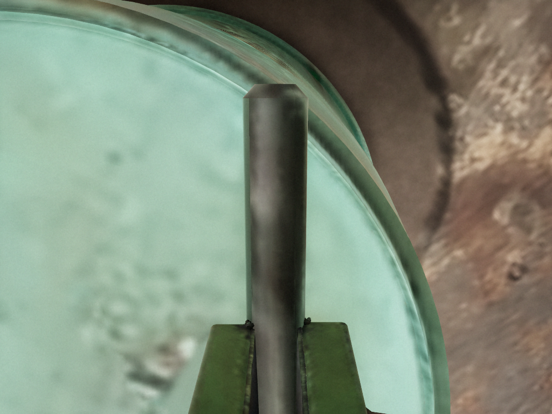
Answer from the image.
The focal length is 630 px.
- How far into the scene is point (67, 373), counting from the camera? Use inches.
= 5.5
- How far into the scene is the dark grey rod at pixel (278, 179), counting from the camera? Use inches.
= 3.5
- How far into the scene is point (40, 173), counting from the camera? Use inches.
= 5.2
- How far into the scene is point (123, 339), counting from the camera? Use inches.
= 5.4
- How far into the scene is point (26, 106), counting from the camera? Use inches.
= 5.1
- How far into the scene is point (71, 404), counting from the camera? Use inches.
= 5.5
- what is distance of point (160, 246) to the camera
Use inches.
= 5.3
